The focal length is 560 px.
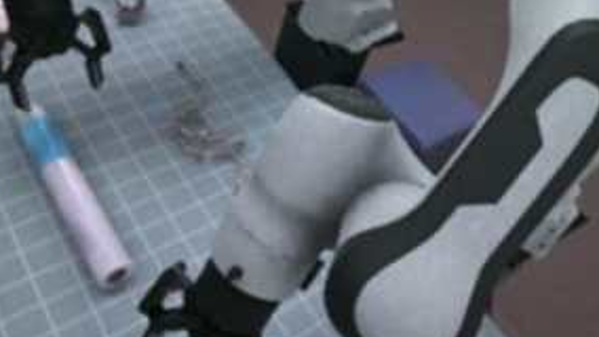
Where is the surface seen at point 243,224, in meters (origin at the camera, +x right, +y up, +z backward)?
(-0.045, -0.043, -0.454)

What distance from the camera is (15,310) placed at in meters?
0.670

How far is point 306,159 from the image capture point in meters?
0.419

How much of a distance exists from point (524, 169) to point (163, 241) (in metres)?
0.548

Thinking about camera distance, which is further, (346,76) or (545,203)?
(346,76)

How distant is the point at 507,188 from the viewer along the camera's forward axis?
13.21 inches

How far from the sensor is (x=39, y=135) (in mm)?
766

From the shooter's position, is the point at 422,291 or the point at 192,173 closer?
the point at 422,291

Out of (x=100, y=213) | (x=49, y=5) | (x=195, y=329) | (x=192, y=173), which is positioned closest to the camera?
(x=195, y=329)

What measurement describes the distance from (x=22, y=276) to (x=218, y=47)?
531 mm

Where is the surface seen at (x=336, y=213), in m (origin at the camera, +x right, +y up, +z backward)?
(0.029, -0.034, -0.444)

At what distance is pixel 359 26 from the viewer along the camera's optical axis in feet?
3.609

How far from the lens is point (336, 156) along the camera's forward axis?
0.415 metres

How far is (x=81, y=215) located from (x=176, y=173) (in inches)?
6.55

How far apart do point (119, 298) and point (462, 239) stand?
0.500m

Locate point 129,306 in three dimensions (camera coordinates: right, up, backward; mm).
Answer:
(-209, -167, -707)

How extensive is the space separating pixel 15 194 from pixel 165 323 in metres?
0.350

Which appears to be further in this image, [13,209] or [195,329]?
[13,209]

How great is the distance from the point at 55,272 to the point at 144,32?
48.7cm

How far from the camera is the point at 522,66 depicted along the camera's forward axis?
338 millimetres

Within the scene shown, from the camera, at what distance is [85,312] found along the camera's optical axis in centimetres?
68.9

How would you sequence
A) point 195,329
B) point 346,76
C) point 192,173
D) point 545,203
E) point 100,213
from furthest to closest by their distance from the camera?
point 346,76
point 192,173
point 100,213
point 195,329
point 545,203

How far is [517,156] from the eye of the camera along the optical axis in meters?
0.331
